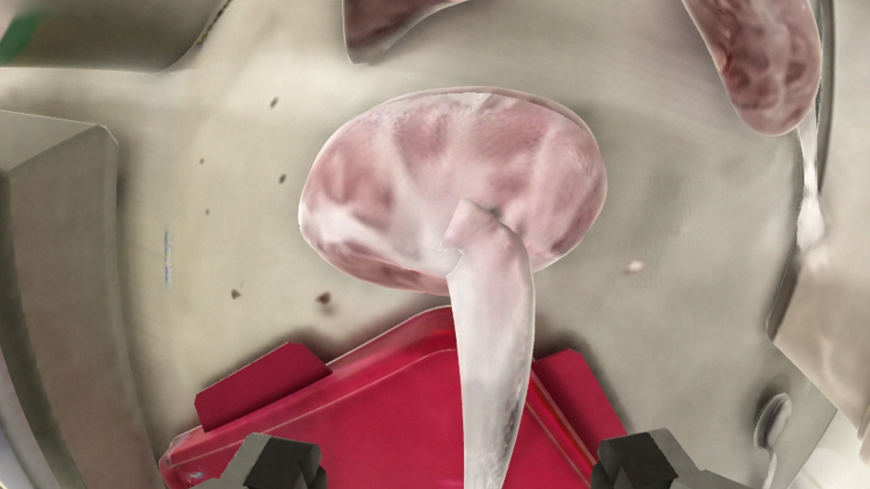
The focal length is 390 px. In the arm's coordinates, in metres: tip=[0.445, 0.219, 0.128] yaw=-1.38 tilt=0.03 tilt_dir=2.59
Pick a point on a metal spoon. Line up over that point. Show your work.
Metal spoon: pixel (776, 422)
Spot straight below the gripper: (456, 292)
Error right in the picture ≈ 0.237 m
Error up in the picture ≈ -0.120 m
Picture right, in the arm's axes = (cos(yaw), sin(yaw)) = (cos(-1.38), sin(-1.38)) = (0.190, -0.982)
Picture up, in the arm's axes = (-sin(yaw), cos(yaw)) = (0.982, 0.190)
Move = error right × picture right + error up × picture up = 0.237 × (0.190, -0.982) + (-0.120) × (0.982, 0.190) = (-0.073, -0.256) m
Goal = tip + move = (0.445, 0.219) + (-0.073, -0.256) = (0.372, -0.037) m
Distance to move = √((-0.073)² + (-0.256)²) = 0.266 m
Lined up already (within 0.02 m)? 0.266 ≥ 0.02, so no
